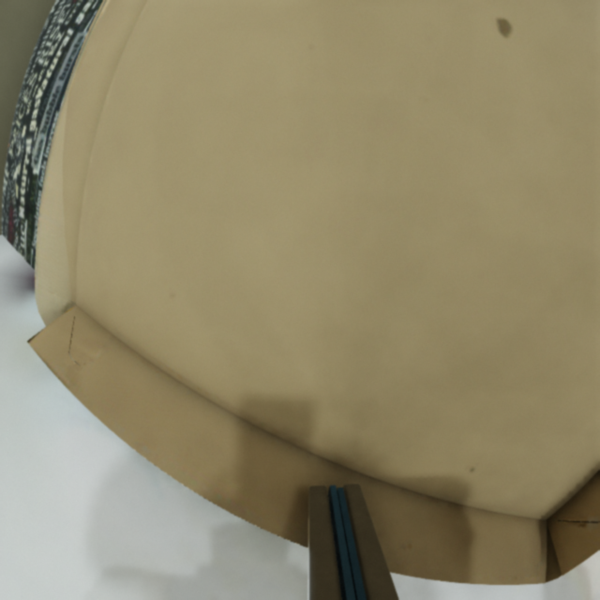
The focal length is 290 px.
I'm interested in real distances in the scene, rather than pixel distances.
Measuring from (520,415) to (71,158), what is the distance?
24.2cm

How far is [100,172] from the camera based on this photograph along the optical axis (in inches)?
4.32

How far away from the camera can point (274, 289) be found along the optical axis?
3.87 inches

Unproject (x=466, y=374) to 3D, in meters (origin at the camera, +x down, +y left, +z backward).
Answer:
(0.025, -0.056, -0.086)

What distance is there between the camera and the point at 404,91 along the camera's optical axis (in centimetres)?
6.9

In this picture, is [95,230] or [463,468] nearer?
[463,468]

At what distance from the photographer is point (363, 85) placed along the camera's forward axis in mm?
72

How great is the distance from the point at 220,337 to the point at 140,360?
0.174 feet

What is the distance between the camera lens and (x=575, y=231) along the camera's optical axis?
0.062 metres

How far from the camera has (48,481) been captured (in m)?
0.103

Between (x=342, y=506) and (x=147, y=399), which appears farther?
(x=147, y=399)

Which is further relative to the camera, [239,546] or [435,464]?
[239,546]

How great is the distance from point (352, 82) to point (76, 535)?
0.234 m

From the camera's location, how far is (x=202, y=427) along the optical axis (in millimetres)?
111

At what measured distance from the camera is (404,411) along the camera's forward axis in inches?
3.78

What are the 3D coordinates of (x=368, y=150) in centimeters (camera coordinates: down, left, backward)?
(-4.4, -2.0, -7.7)
